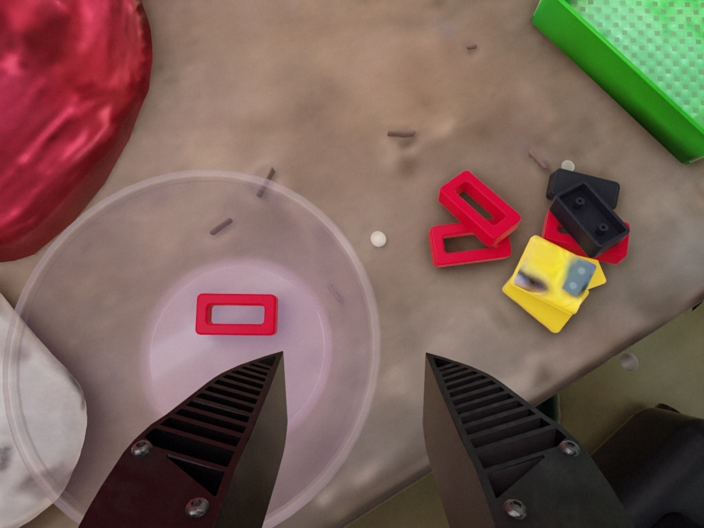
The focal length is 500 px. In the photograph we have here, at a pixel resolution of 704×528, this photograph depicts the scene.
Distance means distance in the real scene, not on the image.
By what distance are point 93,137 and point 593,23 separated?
1.056 feet

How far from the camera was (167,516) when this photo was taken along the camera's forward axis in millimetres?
81

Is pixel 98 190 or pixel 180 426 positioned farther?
pixel 98 190

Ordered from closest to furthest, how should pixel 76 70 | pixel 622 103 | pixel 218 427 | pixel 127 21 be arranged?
pixel 218 427 → pixel 76 70 → pixel 127 21 → pixel 622 103

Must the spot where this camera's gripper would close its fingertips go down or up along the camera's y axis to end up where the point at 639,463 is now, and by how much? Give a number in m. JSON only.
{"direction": "down", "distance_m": 0.280}

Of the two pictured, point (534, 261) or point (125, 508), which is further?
point (534, 261)

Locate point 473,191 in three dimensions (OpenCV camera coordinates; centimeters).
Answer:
(7.3, -4.4, 29.8)

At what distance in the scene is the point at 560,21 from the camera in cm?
30.6

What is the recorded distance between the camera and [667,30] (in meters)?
0.321

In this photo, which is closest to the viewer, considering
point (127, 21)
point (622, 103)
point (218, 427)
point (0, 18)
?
point (218, 427)

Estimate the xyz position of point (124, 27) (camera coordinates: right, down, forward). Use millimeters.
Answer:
(-134, -138, 291)

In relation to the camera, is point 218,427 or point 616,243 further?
point 616,243

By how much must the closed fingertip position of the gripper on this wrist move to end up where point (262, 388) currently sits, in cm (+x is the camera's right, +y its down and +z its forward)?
(-2.2, -0.7, -2.4)

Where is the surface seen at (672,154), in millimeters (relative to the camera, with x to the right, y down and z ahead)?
(203, -70, 315)

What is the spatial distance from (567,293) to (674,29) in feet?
0.634

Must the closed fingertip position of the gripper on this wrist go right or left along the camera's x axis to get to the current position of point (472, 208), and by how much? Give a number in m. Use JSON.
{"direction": "right", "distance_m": 0.069}

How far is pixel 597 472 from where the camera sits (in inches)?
3.59

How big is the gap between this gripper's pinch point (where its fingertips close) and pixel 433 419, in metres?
0.026

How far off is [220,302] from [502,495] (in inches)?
8.91

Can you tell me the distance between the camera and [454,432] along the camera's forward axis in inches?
4.18

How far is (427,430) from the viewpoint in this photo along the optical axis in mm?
135

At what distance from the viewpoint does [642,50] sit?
31.9 cm

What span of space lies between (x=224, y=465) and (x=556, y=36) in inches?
12.89

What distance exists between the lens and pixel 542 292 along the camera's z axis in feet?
0.923

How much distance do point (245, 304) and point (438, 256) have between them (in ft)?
0.384

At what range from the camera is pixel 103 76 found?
0.922 ft

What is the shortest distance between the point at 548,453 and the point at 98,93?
0.964 feet
